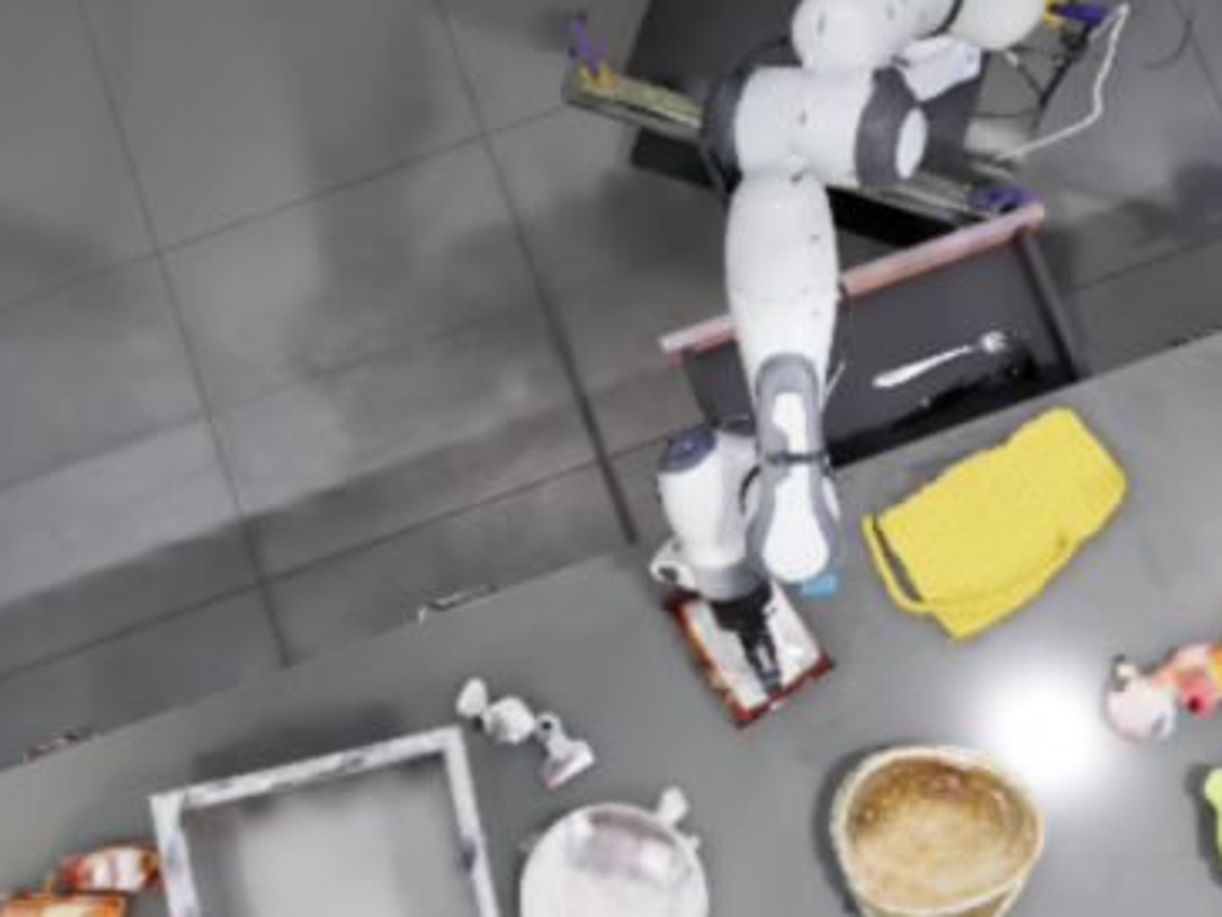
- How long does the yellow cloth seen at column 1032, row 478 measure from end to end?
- 0.30 m.
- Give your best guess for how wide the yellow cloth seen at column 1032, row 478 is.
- 0.17 m.
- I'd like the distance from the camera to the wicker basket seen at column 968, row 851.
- 2.14 m.
